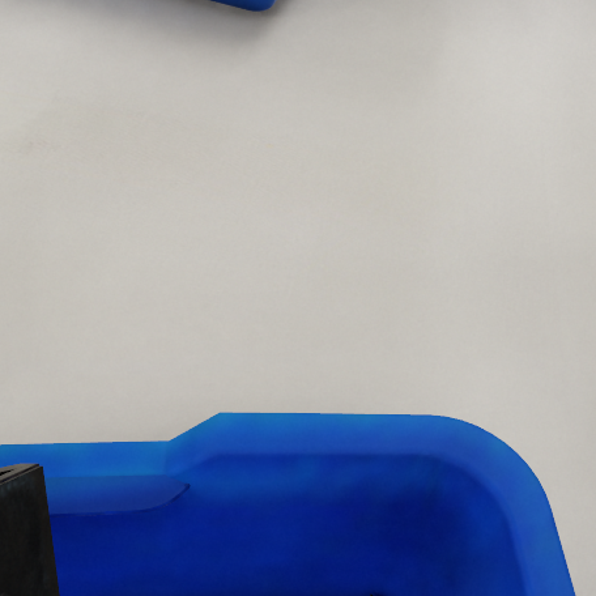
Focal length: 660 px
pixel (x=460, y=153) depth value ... 36.2 cm
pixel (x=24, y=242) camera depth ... 30.0 cm
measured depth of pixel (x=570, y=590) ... 12.0 cm
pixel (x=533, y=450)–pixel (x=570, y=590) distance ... 11.9 cm
